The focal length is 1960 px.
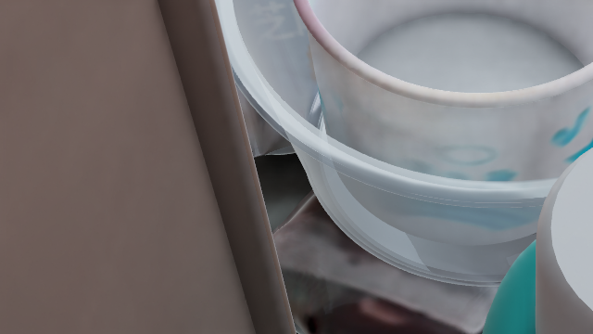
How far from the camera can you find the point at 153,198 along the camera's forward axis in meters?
0.284

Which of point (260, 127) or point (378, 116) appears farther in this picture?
point (260, 127)

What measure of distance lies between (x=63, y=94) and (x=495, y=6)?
43.3 centimetres

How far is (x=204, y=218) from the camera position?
1.010 feet

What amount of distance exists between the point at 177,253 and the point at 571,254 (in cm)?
6.6

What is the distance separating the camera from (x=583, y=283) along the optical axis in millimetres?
259

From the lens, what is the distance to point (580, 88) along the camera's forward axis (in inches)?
22.26

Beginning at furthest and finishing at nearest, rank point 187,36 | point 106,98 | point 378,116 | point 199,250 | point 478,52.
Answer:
point 478,52
point 378,116
point 199,250
point 187,36
point 106,98

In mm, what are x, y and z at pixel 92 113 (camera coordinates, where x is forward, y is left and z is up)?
(258, 27, 7)

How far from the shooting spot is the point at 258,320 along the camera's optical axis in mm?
341

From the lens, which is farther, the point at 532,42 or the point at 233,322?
the point at 532,42

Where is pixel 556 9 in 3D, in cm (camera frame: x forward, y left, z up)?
(65.3, -8.7, 5.2)

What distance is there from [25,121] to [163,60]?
46 mm

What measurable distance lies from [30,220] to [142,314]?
0.047m

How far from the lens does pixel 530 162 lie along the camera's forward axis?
1.919ft

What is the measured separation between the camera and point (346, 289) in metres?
0.614

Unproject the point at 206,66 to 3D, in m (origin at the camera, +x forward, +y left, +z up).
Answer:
(0.287, 0.013, 0.015)

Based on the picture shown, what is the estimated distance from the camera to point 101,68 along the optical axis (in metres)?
0.259

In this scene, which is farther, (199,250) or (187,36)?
(199,250)

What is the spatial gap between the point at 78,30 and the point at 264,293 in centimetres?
9.7

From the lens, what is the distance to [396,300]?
24.09 inches

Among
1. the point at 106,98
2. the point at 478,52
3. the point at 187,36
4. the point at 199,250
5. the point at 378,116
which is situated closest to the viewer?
the point at 106,98
